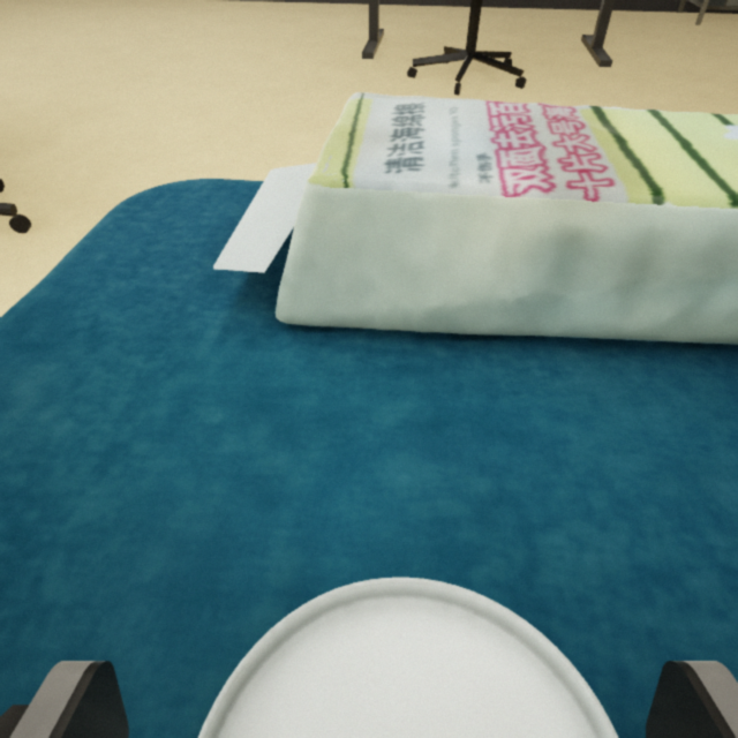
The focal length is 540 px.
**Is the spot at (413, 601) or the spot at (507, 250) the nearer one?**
spot at (413, 601)

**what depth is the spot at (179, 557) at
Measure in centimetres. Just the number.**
17.7

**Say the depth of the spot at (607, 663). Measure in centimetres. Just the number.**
15.4

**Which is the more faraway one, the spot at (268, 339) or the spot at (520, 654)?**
spot at (268, 339)

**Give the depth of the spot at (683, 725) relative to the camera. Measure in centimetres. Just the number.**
7.9

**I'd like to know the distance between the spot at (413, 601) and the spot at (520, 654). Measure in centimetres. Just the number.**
1.7

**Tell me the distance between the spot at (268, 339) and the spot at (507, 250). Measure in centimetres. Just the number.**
11.6

